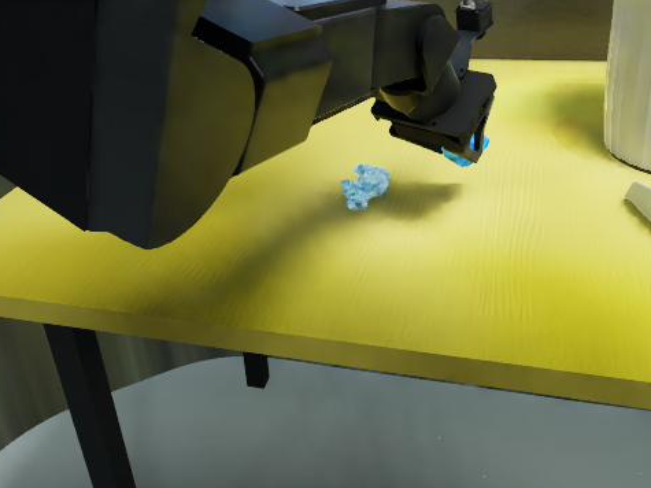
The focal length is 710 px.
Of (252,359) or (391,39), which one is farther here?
(252,359)

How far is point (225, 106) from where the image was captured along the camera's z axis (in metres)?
0.33

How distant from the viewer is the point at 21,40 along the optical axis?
284 millimetres

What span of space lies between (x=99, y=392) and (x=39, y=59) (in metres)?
0.70

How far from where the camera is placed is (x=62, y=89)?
0.28 metres

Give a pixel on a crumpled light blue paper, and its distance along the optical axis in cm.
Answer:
(366, 183), 76.2 cm

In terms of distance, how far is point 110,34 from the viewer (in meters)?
0.26

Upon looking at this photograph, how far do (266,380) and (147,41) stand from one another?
1.38 m

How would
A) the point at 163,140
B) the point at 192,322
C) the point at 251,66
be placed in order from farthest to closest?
the point at 192,322, the point at 251,66, the point at 163,140

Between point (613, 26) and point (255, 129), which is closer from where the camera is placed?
point (255, 129)

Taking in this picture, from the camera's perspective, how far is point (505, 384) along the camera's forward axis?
0.55 meters

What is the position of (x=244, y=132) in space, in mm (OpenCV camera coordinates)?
(-42, -58, 365)

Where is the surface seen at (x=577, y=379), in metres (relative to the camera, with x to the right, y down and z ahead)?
(0.183, 0.098, 0.526)

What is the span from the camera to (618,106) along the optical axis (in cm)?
79.4

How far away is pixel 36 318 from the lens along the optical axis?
644mm

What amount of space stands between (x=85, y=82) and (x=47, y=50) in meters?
0.02

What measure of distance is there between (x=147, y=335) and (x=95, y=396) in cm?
33.0

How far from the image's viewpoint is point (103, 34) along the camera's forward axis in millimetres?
263
